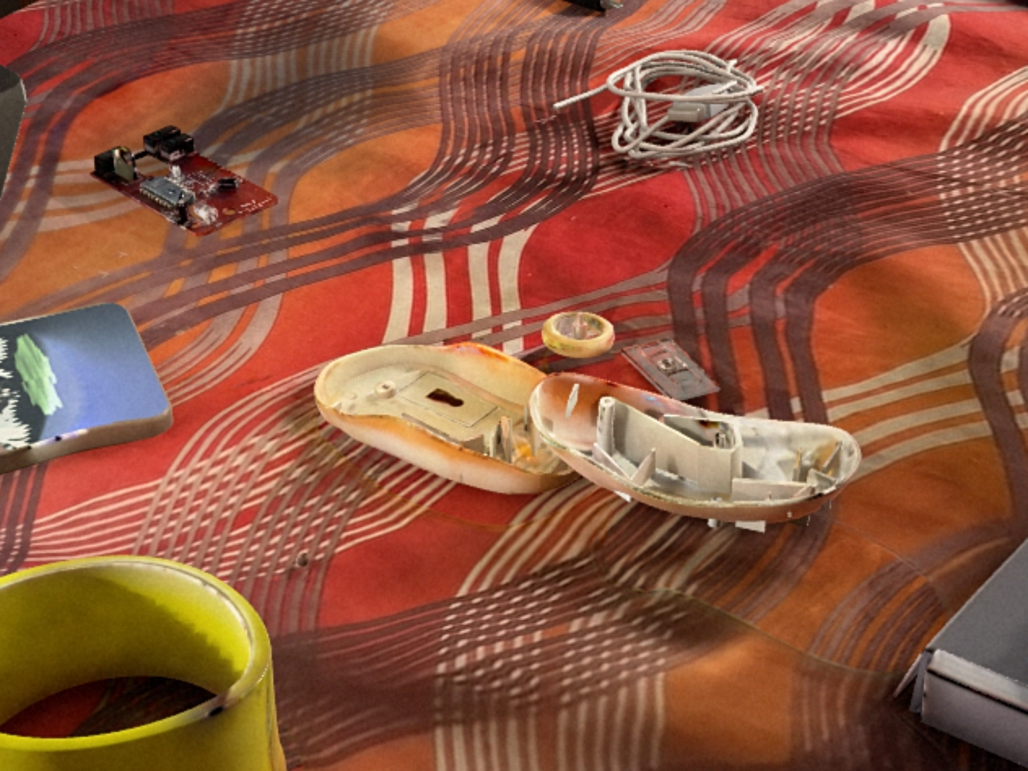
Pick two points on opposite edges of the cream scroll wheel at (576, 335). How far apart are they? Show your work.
Real size ≈ 2.4 cm
Endpoints: (541, 335), (614, 335)
Size in the image = 614 − 541 = 73 px
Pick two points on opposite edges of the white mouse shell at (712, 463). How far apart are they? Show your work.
Real size ≈ 9.3 cm
Endpoints: (535, 427), (842, 491)
Size in the image = √((842 − 535)² + (491 − 427)²) = 314 px
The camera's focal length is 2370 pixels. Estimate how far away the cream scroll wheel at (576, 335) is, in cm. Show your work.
Depth = focal length × real size / size in the image = 2370 × 2.4 / 73 = 77.9 cm
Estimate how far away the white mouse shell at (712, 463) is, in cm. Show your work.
Depth = focal length × real size / size in the image = 2370 × 9.3 / 314 = 70.2 cm
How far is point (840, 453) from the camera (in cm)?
69.9
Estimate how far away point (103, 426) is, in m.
0.753
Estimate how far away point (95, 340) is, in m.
0.798
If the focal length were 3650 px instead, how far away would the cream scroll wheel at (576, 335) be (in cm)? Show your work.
Depth = focal length × real size / size in the image = 3650 × 2.4 / 73 = 120.0 cm
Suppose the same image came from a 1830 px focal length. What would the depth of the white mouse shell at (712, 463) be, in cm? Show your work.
Depth = focal length × real size / size in the image = 1830 × 9.3 / 314 = 54.2 cm
